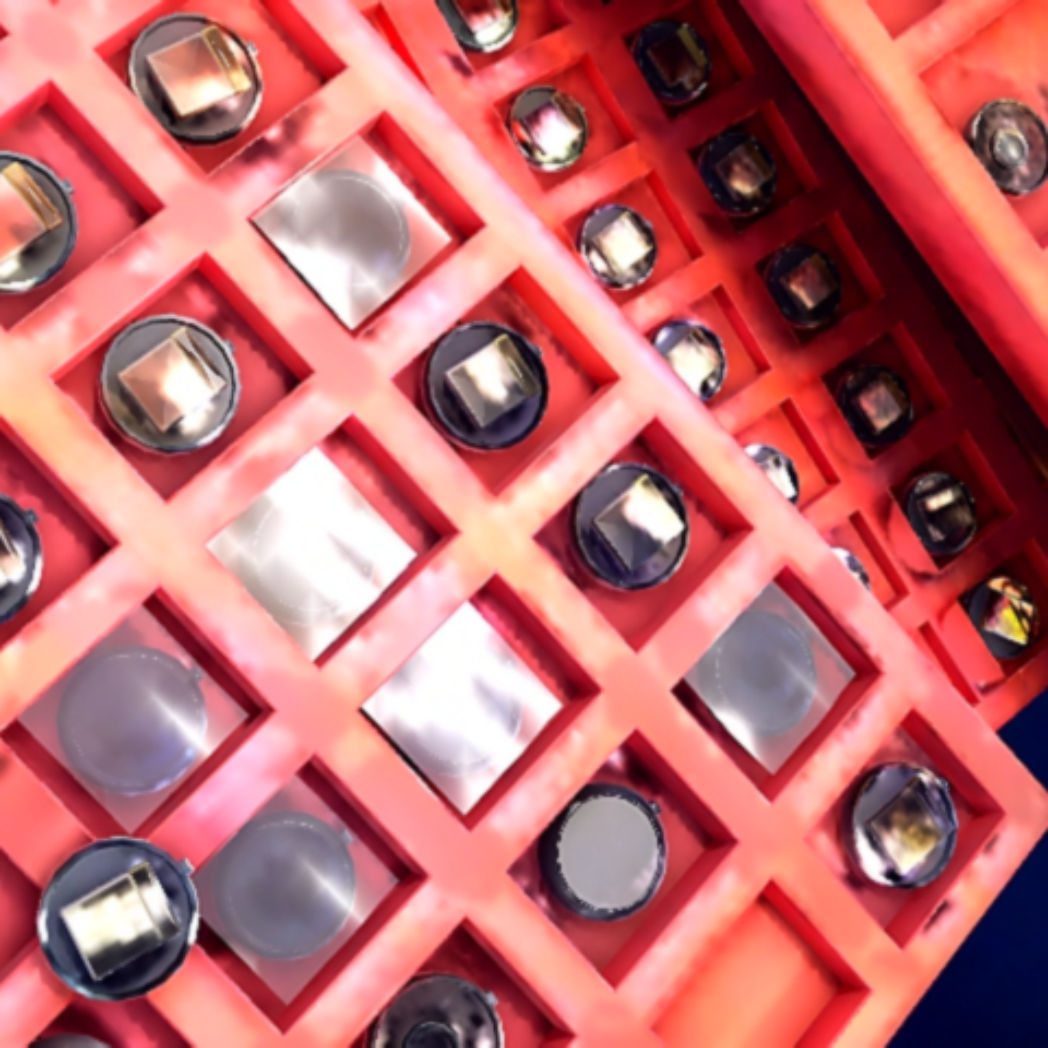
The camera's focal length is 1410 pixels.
* **width across the watch movement near x=114, y=911:** 4.5 cm
* **camera proximity the watch movement near x=114, y=911 vs the translucent grey disc near x=745, y=673:** The watch movement
* **the watch movement near x=114, y=911 distance from the translucent grey disc near x=745, y=673:** 22.5 cm
